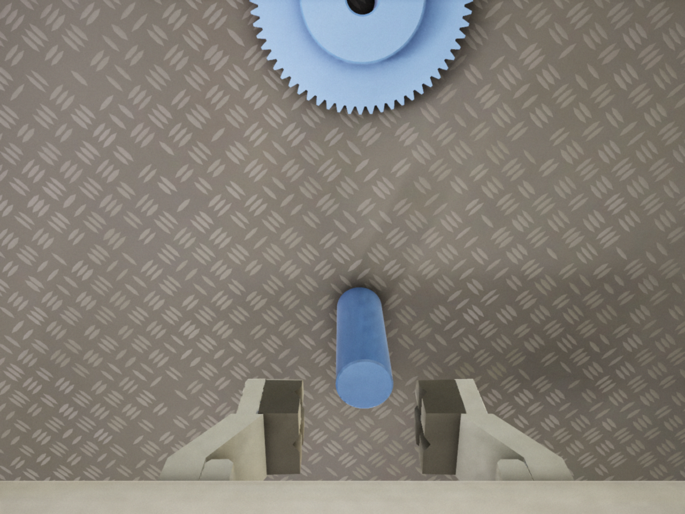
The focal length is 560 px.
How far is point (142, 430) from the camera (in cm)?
22.1
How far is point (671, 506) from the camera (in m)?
0.09
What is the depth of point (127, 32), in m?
0.17
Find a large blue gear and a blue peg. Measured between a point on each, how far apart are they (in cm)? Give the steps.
Large blue gear: pixel (418, 37), depth ≈ 16.1 cm
Blue peg: pixel (360, 314), depth ≈ 17.8 cm
Difference across the image ≈ 8.3 cm
Depth difference = 17.8 - 16.1 = 1.7 cm
Straight-line distance = √(difference across the image² + depth difference²) = √(8.3² + 1.7²) = 8.5 cm
